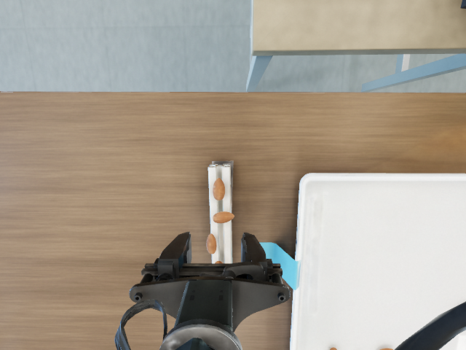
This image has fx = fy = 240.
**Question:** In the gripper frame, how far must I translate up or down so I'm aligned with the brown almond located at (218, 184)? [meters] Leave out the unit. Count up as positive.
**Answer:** 0.053

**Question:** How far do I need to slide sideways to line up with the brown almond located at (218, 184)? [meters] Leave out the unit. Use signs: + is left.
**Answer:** -0.002

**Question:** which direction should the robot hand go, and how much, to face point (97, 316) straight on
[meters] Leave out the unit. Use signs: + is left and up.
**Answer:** 0.142, -0.113

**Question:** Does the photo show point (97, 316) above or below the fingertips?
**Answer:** below

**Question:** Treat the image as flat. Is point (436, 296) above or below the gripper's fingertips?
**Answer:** below

